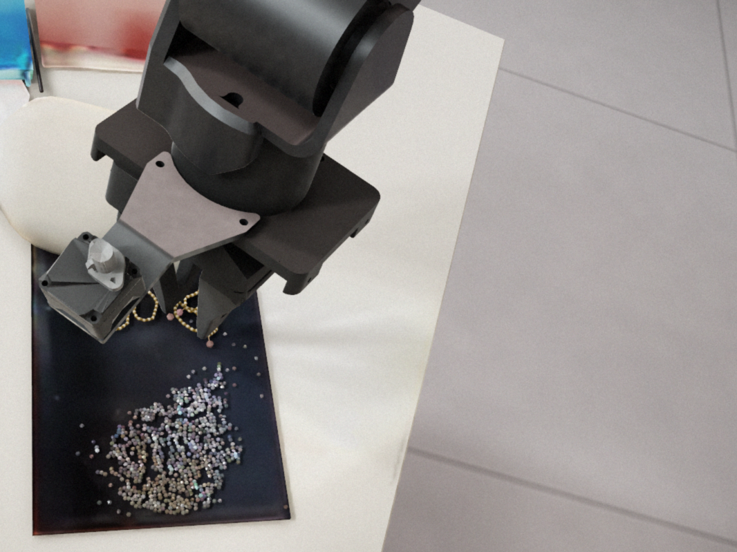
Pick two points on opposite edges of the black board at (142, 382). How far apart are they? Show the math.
Real size ≈ 10.7 cm
Endpoints: (31, 390), (269, 375)
Size in the image = √((269 − 31)² + (390 − 375)²) = 238 px
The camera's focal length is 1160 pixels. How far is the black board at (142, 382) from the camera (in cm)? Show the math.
Distance from the camera = focal length × real size / size in the image = 1160 × 10.7 / 238 = 52.2 cm
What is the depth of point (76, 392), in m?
0.506
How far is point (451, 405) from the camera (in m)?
1.477
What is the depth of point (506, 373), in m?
1.541
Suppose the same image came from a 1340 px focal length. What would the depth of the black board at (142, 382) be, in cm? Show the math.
Distance from the camera = focal length × real size / size in the image = 1340 × 10.7 / 238 = 60.2 cm
